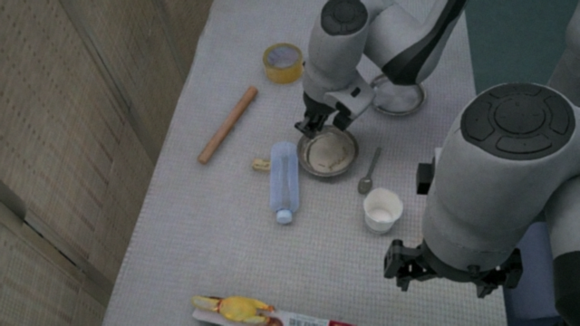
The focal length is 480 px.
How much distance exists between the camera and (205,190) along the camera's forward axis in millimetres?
1056

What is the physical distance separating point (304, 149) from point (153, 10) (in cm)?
82.4

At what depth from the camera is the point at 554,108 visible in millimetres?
325

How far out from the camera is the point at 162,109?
160.4 centimetres

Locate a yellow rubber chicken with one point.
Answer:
[243,310]

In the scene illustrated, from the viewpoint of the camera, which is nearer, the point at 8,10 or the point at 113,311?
the point at 8,10

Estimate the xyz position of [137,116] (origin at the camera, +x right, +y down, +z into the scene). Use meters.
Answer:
(-0.434, -0.133, 1.366)

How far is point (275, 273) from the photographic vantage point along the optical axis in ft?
3.079

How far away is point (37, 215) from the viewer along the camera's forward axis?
2.812 feet

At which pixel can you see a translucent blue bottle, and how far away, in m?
(285,200), 0.962 m

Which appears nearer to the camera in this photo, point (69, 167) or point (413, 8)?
point (69, 167)

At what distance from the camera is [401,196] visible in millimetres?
1010

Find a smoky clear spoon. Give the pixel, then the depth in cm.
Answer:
[365,185], 103.0 cm

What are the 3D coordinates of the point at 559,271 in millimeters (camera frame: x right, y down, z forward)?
(191, 77, 341)

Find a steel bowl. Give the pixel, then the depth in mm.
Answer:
(352, 143), 1053 mm

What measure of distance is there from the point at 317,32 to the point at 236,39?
25.40 inches

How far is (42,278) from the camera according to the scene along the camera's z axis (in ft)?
2.824

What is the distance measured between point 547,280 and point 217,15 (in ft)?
3.540

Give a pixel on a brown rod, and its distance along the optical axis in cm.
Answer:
(207, 151), 108.4 cm

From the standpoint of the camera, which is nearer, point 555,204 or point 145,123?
point 555,204

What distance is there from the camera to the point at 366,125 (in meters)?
1.120

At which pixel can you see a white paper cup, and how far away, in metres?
[377, 207], 0.987 metres

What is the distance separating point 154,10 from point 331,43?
1042 millimetres
